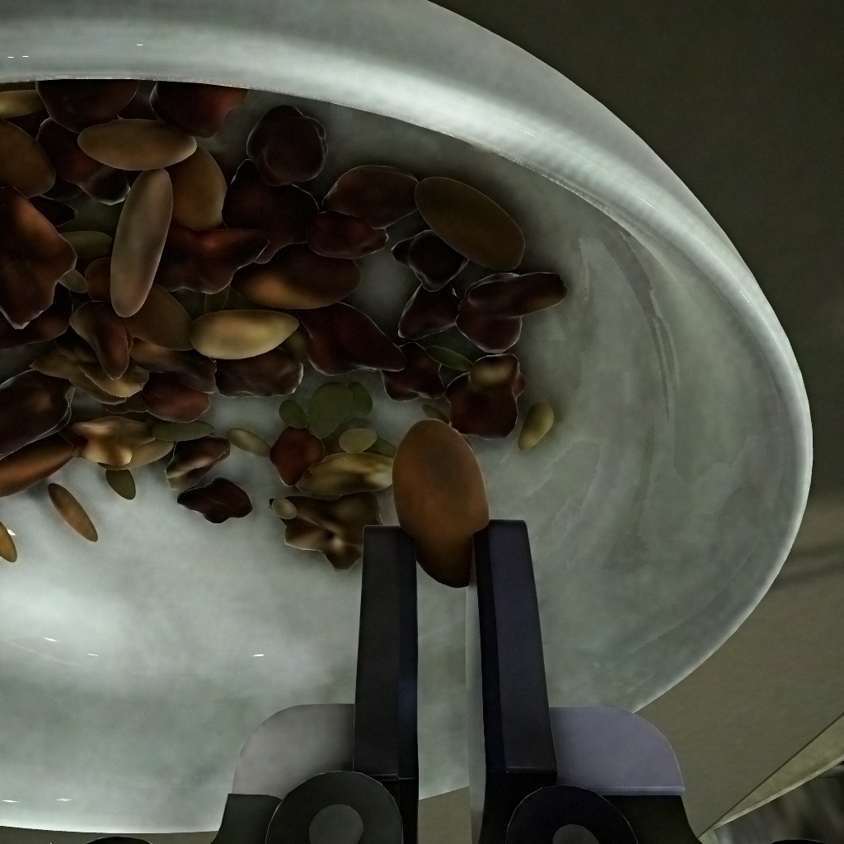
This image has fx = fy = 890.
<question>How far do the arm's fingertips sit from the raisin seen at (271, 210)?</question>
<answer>~6 cm</answer>
